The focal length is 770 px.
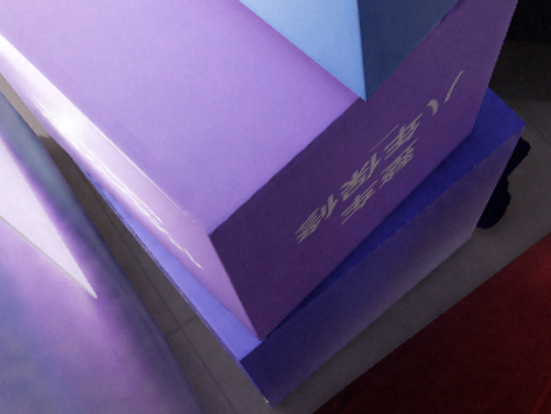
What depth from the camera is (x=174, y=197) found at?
58.5 centimetres

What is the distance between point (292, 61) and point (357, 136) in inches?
3.59

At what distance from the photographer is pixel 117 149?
60.4cm

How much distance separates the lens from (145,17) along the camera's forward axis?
644 millimetres

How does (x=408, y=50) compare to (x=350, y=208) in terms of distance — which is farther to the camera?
(x=350, y=208)

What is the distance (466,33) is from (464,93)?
0.158 metres

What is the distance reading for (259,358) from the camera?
1.000 m

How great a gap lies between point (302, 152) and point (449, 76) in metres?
0.236

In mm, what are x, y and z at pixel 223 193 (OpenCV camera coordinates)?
(-37, -10, 583)

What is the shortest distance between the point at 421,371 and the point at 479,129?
0.444 m

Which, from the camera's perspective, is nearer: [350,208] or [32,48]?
[32,48]

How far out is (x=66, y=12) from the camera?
0.651 m

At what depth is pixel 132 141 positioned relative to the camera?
1.982ft

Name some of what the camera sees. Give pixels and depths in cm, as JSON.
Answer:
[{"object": "blue violet box", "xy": [297, 355], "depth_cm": 116.5}]

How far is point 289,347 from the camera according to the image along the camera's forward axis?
3.524 feet

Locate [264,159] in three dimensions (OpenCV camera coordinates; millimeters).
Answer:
(-7, -36, 590)

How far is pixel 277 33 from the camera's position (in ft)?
2.067
